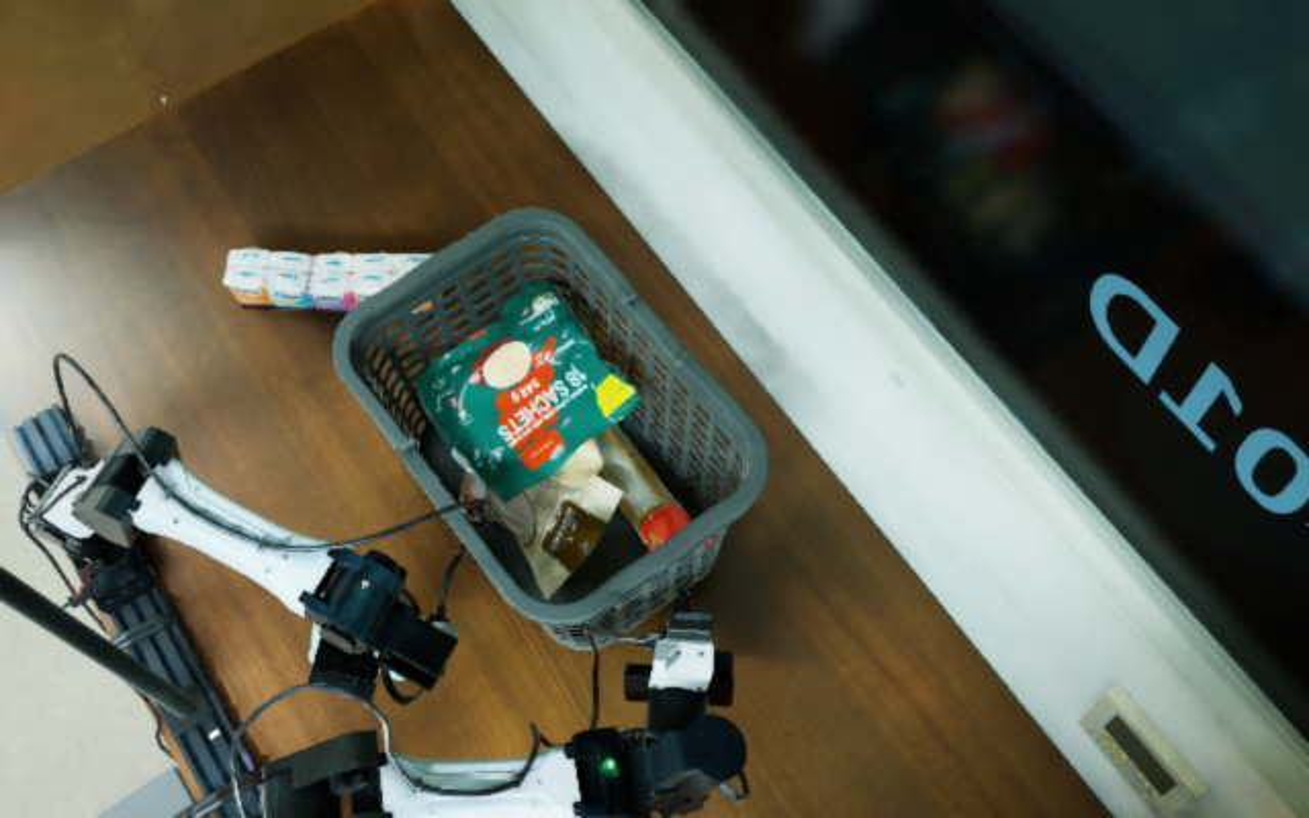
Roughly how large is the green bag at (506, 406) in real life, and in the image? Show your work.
Physical size: about 19.6 cm
Endpoints: (450, 451), (590, 339)
Size in pixels = sqrt((590 - 450)^2 + (451 - 339)^2) = 179 px
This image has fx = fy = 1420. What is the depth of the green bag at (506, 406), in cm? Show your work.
Depth = focal length * physical size / size in pixels = 1420 * 19.6 / 179 = 155.5 cm
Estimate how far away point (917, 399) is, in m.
1.382
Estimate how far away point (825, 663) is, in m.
1.612
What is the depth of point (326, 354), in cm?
181.2
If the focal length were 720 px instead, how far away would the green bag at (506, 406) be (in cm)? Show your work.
Depth = focal length * physical size / size in pixels = 720 * 19.6 / 179 = 78.8 cm
